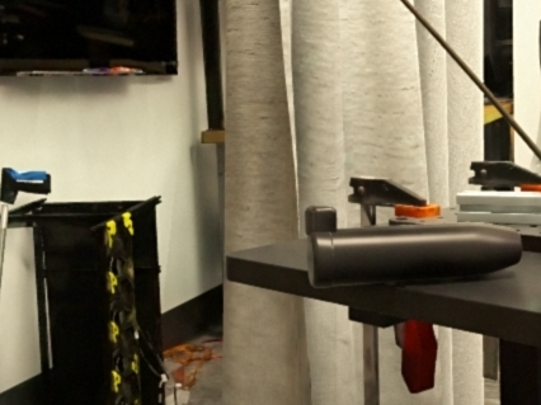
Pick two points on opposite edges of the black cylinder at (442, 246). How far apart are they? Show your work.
Actual size: about 15.3 cm
Edge pixels: (306, 246), (521, 246)
Apparent size = 521 - 306 = 215 px
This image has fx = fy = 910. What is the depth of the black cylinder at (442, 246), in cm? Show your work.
Depth = focal length * actual size / apparent size = 910 * 15.3 / 215 = 64.8 cm
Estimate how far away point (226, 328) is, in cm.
134.3
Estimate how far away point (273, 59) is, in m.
1.293
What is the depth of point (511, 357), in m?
0.894
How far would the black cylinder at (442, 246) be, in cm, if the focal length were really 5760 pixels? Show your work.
Depth = focal length * actual size / apparent size = 5760 * 15.3 / 215 = 409.9 cm
